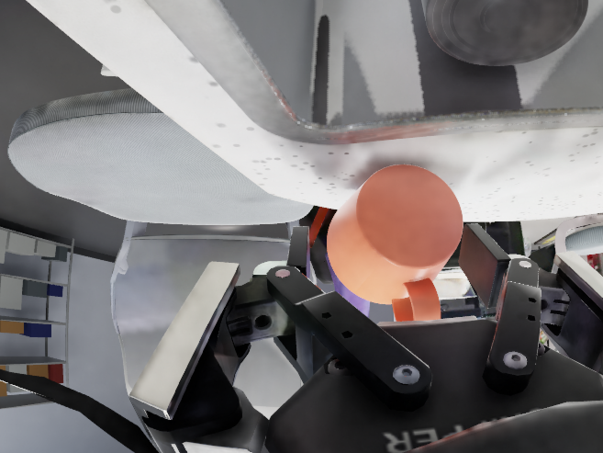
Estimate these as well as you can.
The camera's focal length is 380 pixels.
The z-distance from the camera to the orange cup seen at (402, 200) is 0.142 m.
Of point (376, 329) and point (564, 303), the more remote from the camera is point (564, 303).
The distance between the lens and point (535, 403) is 0.064 m.
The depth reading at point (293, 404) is 0.074 m.
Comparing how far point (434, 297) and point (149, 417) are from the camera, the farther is point (434, 297).
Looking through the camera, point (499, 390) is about 0.069 m away.
